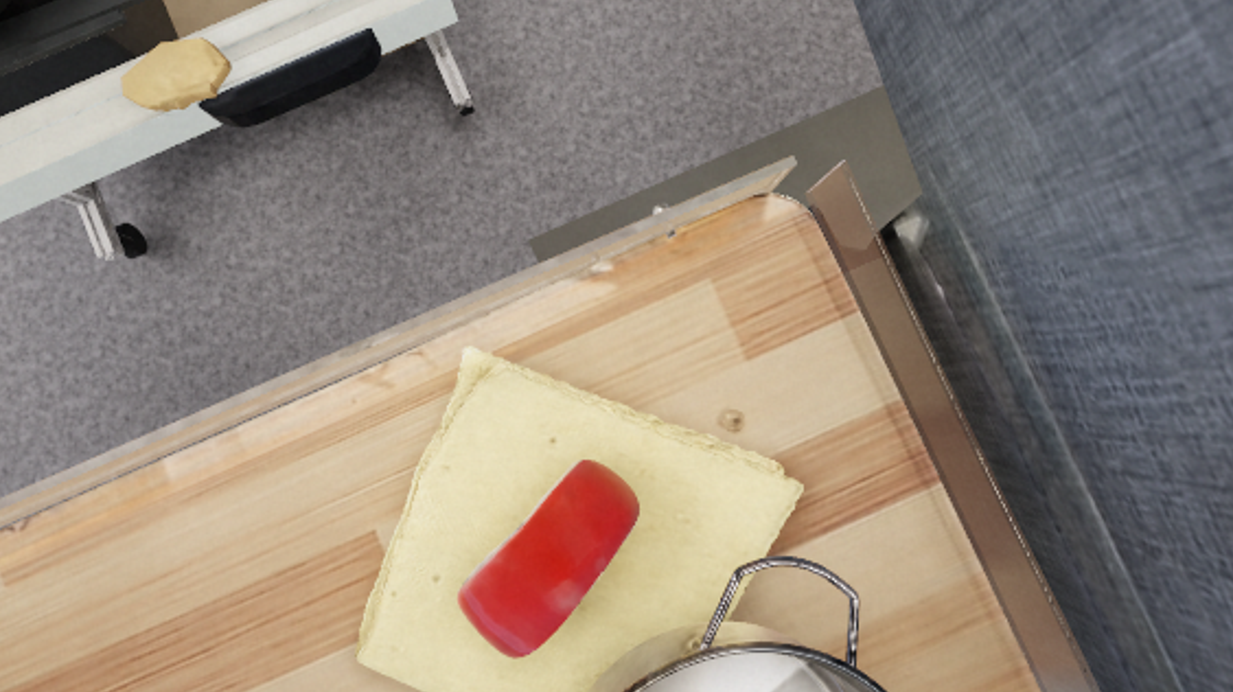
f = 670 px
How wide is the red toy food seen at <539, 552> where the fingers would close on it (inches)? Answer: 1 in
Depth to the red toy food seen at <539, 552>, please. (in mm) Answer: 179 mm
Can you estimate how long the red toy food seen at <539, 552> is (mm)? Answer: 59 mm
